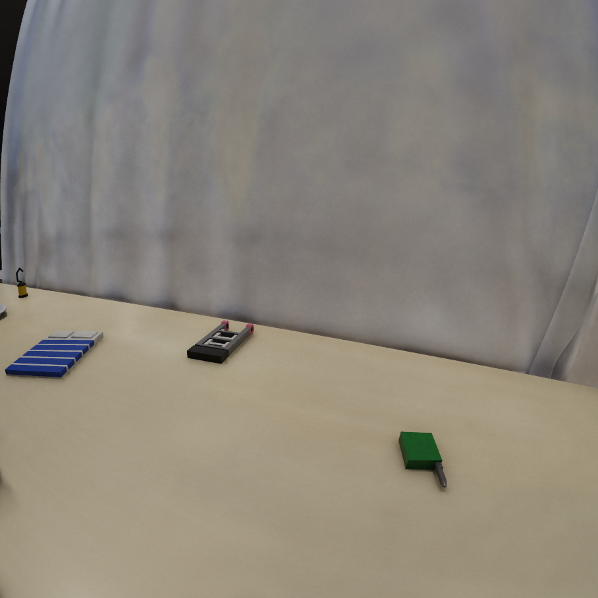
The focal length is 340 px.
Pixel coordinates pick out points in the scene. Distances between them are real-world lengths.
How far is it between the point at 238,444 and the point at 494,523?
160 millimetres

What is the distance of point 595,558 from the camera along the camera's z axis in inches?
3.66

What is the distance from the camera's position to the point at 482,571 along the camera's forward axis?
0.105m

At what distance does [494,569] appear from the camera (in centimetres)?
10.5

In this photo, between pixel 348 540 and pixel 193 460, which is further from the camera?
pixel 193 460

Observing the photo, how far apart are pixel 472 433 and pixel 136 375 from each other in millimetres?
279

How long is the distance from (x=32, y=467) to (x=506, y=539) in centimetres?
27.5

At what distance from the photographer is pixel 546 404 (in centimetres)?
25.4

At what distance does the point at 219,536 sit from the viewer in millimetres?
128

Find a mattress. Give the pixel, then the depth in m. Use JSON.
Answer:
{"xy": [53, 351], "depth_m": 0.288}

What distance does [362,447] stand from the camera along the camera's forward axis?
201mm

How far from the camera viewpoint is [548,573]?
0.309 ft

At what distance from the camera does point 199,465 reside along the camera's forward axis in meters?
0.175

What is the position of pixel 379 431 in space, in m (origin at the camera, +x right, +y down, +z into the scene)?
(0.056, 0.090, 0.219)

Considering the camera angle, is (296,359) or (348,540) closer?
(348,540)

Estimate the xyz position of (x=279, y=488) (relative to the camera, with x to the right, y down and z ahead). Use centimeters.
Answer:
(-1.0, 10.0, 16.3)

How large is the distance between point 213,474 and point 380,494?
94 mm

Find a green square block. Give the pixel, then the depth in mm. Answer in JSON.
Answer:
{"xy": [415, 445], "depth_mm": 191}

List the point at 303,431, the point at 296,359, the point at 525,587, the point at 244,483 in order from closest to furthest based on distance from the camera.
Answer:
the point at 525,587 < the point at 244,483 < the point at 303,431 < the point at 296,359
